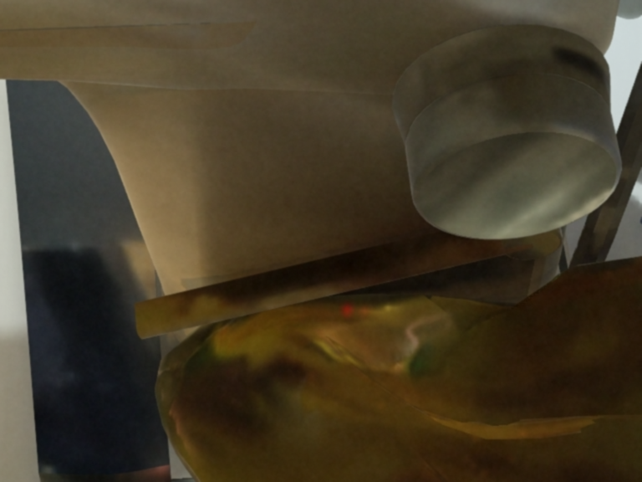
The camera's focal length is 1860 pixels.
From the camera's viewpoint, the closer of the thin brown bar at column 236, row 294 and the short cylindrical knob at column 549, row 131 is the short cylindrical knob.
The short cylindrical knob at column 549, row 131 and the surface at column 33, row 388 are 18.9 cm apart.
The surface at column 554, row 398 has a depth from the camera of 50.0 cm.
